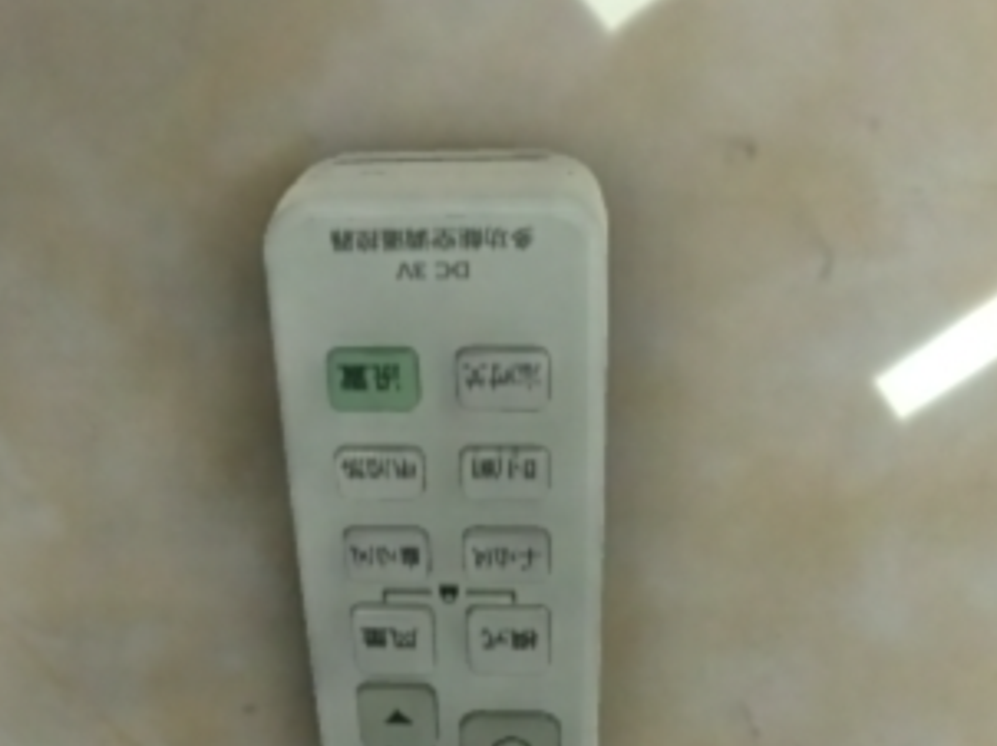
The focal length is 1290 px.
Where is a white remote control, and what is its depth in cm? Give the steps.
Position in the image: (453, 513)
Opposite edges: (307, 620), (600, 620)
Size in the image = 600 − 307 = 293 px
True size ≈ 3.5 cm
Depth = focal length × true size ÷ size in the image = 1290 × 3.5 ÷ 293 = 15.4 cm
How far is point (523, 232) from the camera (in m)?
0.128
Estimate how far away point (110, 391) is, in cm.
16.2
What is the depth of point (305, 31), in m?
0.137
